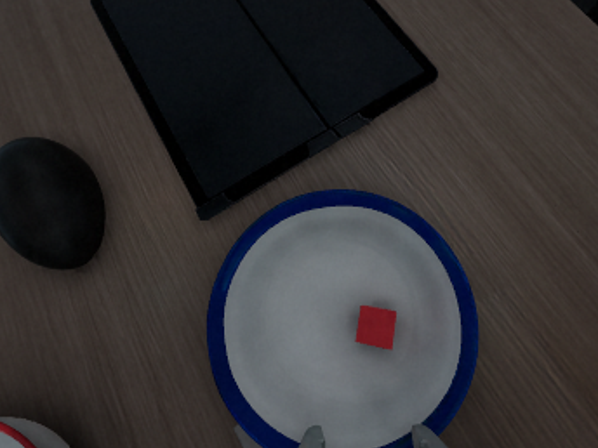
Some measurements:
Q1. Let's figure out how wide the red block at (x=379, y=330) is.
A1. About 0.8 inches

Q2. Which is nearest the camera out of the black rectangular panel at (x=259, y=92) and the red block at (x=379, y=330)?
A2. The red block

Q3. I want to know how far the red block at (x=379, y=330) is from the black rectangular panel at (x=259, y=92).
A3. About 7.7 inches

